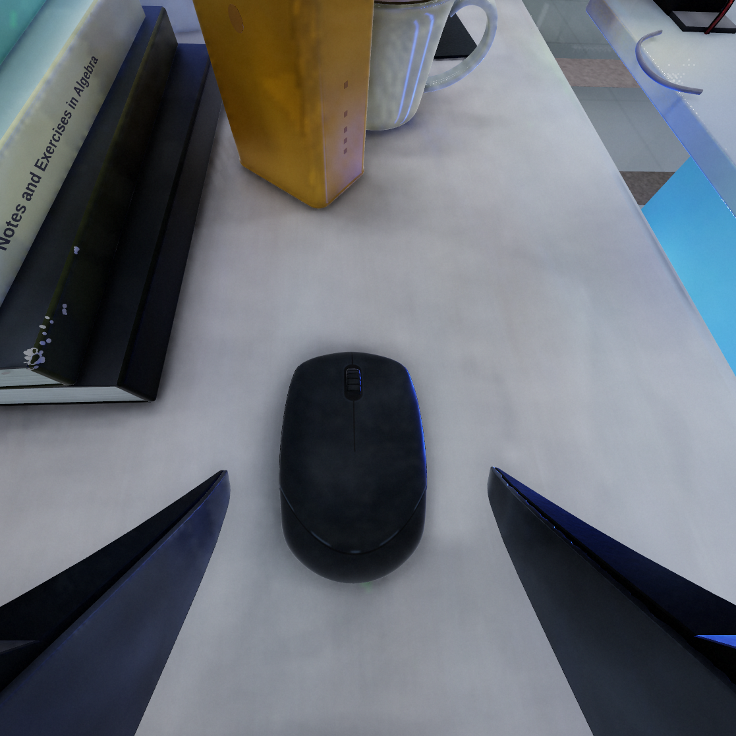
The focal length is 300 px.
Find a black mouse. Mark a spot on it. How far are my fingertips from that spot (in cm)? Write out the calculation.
Where the fingertips would meet: pixel (359, 485), depth ≈ 10.3 cm
Black mouse: pixel (371, 523), depth ≈ 10.4 cm
Forward = object depth - fingertip depth = 10.4 - 10.3 = 0.1 cm
Right of the fingertips ≈ 0.4 cm
Down from the fingertips ≈ 1.4 cm
Distance = sqrt(forward^2 + right^2 + down^2) = sqrt(0.1^2 + 0.4^2 + 1.4^2) = 1.5 cm
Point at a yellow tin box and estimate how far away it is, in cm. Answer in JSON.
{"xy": [261, 51], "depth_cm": 14.3}
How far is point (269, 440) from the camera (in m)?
0.146
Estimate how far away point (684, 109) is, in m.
0.281
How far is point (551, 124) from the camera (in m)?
0.255
